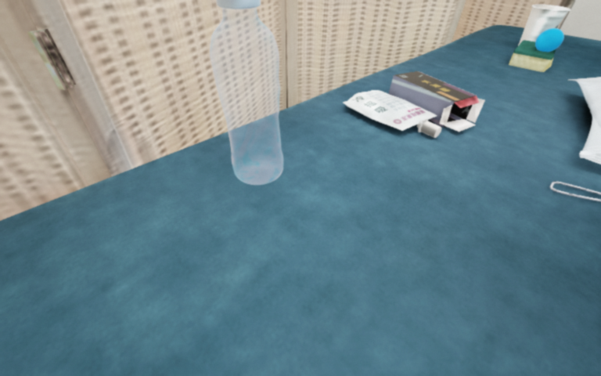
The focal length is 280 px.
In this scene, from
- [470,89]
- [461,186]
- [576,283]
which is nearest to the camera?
[576,283]

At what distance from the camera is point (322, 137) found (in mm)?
372

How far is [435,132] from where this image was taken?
1.192 feet

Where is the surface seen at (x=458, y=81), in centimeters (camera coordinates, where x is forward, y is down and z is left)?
(53.2, -20.6, -30.4)

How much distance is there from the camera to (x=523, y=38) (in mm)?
700

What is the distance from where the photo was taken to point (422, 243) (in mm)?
243

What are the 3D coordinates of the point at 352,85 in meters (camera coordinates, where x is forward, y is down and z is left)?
(0.506, -0.188, -0.096)

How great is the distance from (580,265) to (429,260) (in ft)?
0.41

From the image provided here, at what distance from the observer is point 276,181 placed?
11.91 inches

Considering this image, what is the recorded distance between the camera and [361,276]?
0.22m

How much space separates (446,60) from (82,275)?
737 millimetres

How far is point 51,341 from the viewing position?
18.0 centimetres

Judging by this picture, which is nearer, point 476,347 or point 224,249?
point 476,347

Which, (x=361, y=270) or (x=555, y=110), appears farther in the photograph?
(x=555, y=110)

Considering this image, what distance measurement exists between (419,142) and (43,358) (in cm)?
40.8

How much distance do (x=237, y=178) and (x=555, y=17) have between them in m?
0.83

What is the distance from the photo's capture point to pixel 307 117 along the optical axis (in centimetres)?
41.4

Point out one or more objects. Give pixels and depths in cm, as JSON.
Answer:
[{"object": "clear bottle", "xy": [254, 133], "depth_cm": 25.0}, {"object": "blue ball", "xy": [557, 37], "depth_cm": 55.9}, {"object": "white spout pouch", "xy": [404, 117], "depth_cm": 38.6}]
